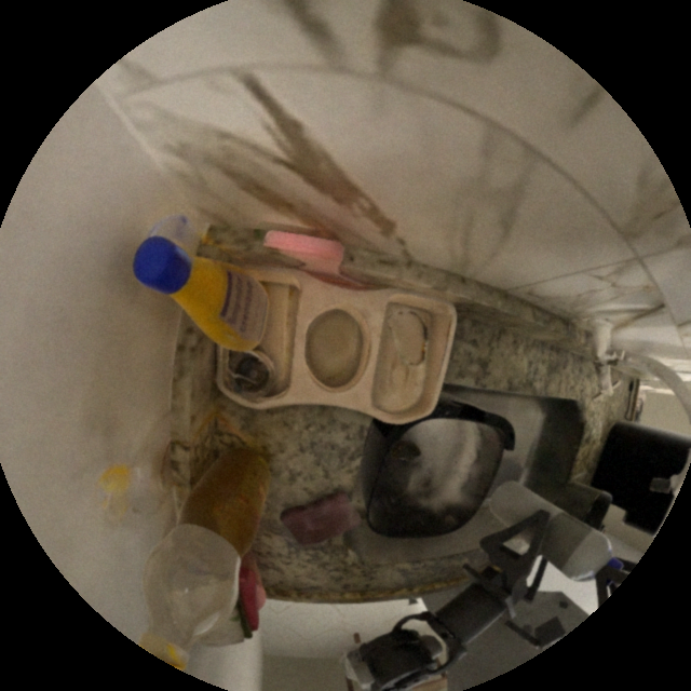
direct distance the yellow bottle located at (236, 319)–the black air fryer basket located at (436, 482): 50.8 centimetres
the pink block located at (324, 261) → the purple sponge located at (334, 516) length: 29.3 centimetres
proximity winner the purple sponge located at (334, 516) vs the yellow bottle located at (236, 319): The yellow bottle
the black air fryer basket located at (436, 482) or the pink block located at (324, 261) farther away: The black air fryer basket
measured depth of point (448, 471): 46.0 centimetres
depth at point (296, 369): 24.9 centimetres
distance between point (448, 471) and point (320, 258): 49.8 centimetres
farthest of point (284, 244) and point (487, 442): Point (487, 442)
